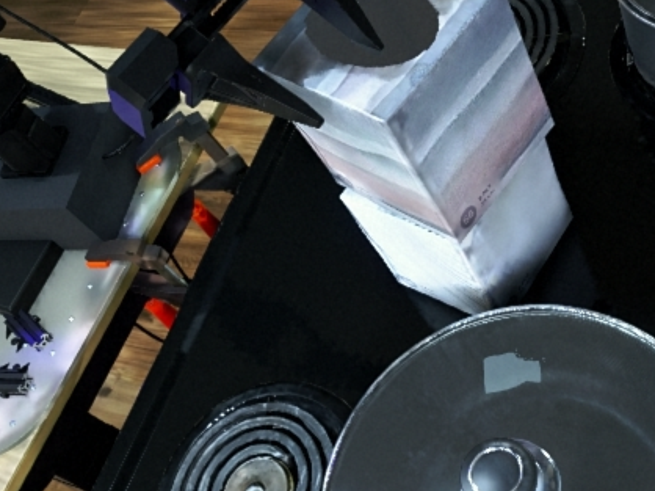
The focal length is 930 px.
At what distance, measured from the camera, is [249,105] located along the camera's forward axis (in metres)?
0.55

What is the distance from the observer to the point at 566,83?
813 millimetres

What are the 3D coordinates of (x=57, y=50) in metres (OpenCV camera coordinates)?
(-0.360, -0.261, 1.314)

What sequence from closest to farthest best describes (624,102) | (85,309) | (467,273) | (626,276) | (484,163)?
(484,163), (467,273), (626,276), (624,102), (85,309)

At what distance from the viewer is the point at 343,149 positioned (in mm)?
596

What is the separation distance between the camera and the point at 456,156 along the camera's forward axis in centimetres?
56.7

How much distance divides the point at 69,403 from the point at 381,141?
0.64 meters

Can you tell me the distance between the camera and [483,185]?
598 millimetres

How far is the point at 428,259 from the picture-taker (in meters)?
0.68

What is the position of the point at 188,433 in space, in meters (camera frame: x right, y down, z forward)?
(-0.112, 0.154, 0.778)

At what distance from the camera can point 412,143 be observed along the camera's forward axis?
534mm

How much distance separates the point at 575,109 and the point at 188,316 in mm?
385

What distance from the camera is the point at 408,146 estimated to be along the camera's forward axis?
53.3 centimetres

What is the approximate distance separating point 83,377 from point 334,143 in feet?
1.88

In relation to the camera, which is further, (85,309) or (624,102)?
(85,309)

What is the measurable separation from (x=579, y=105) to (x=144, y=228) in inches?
19.93

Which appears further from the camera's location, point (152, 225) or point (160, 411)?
point (152, 225)
